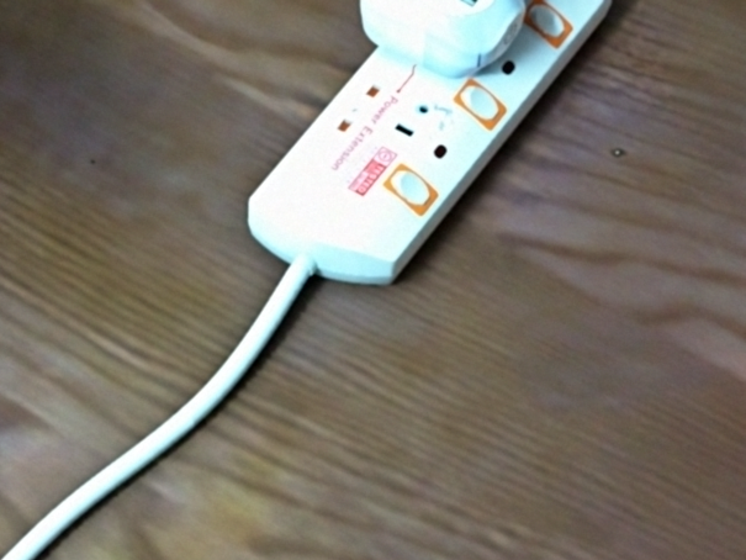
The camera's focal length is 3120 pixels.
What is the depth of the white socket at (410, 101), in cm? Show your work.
True size ≈ 6.7 cm
Edges: (364, 64), (486, 162)
Apparent size = √((486 - 364)² + (162 - 64)²) = 156 px
Distance = focal length · true size / apparent size = 3120 · 6.7 / 156 = 134.0 cm
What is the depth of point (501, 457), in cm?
123.2
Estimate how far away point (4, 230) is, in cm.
128.8
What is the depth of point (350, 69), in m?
1.340
